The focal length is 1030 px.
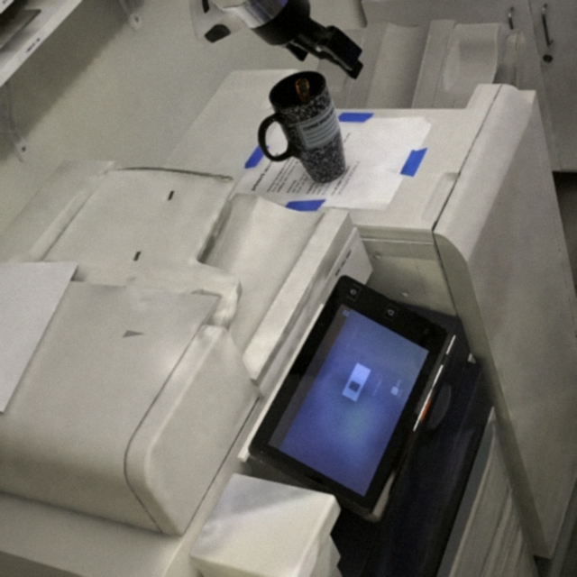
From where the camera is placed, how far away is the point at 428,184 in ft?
4.966

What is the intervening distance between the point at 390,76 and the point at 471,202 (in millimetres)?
432

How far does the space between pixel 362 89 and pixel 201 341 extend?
79.5 cm

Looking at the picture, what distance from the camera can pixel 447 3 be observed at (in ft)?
8.524

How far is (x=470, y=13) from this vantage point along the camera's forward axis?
2.592 m

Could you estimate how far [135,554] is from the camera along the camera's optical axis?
46.35 inches

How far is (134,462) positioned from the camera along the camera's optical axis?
3.632ft

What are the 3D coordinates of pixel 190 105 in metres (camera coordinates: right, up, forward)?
(-0.203, 0.381, 2.148)

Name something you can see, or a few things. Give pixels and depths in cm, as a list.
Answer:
- office machine (95, 389): 119.5 cm
- black patterned mug (325, 165): 156.1 cm

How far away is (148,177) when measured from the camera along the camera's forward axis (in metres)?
1.494

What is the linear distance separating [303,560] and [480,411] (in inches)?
22.41

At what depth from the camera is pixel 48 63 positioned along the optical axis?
5.875 feet

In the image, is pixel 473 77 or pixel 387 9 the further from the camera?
pixel 387 9

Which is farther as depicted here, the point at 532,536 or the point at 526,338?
the point at 532,536

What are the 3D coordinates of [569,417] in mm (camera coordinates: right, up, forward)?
(546, -251, 2008)

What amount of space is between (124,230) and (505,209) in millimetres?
577

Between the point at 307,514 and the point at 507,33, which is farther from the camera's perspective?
the point at 507,33

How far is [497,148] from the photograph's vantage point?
1.557 metres
